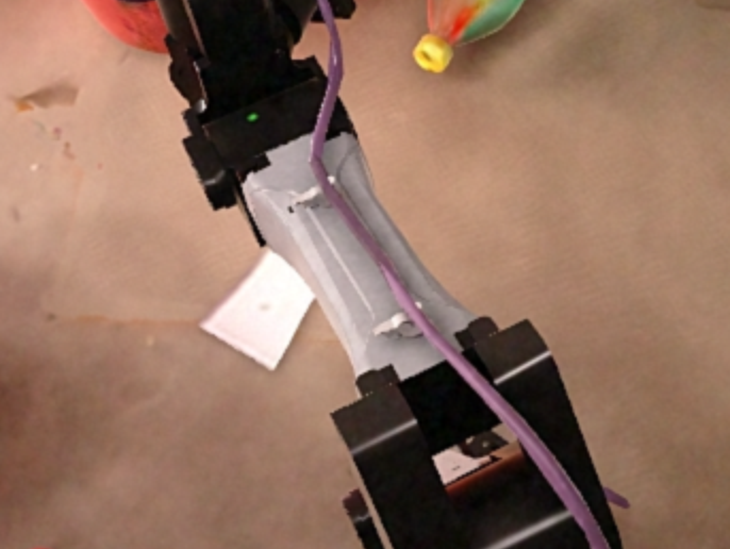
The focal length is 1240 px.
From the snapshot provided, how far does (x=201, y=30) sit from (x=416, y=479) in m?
0.266

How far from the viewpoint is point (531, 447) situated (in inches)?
18.45

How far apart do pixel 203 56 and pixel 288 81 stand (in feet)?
0.157

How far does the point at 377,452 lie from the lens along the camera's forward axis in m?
0.487

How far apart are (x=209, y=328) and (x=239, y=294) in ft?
0.123

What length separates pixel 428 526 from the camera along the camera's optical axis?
1.638ft

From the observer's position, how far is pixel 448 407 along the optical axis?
0.526 meters

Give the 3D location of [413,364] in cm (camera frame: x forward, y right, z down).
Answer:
(51.0, 2.0, 3.7)

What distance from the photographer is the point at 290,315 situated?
1017 mm

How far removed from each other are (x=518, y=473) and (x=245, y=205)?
0.213 metres

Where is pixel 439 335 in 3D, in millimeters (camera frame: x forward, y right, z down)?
(503, 31, 25)

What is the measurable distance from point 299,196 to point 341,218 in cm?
2.9

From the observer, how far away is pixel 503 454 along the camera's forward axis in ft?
1.839

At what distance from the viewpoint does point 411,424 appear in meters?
0.489

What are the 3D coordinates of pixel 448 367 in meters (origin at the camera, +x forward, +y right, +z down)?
(0.511, 0.035, 0.038)

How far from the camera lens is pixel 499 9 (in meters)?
1.075

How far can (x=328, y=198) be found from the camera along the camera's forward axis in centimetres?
58.4
